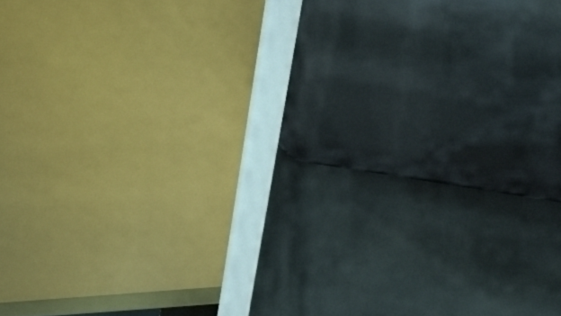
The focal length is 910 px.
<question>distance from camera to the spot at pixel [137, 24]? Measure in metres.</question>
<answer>0.296 metres.</answer>
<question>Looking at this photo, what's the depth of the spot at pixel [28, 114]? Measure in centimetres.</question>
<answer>The depth is 31.2 centimetres.</answer>
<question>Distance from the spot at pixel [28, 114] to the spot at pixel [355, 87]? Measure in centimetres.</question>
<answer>Estimated: 11.2 centimetres.</answer>
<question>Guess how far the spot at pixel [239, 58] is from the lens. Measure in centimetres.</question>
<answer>30.1 centimetres or so.</answer>
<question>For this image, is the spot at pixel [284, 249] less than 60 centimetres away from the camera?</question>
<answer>yep</answer>
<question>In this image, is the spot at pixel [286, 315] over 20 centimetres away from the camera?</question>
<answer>yep</answer>
